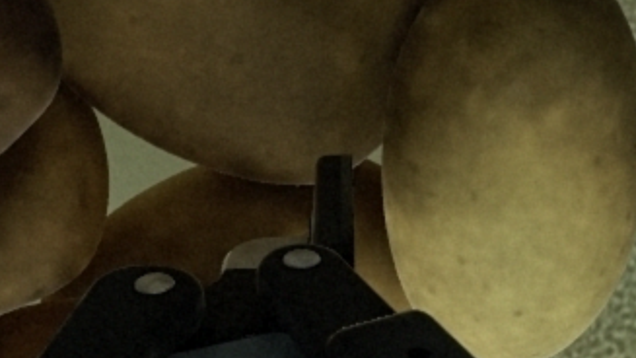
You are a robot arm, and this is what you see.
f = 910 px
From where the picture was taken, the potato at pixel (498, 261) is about 6.4 inches away.
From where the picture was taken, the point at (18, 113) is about 5.2 inches away.
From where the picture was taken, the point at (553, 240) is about 6.3 inches away.
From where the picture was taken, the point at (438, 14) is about 6.5 inches away.
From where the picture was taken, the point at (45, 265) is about 6.4 inches away.
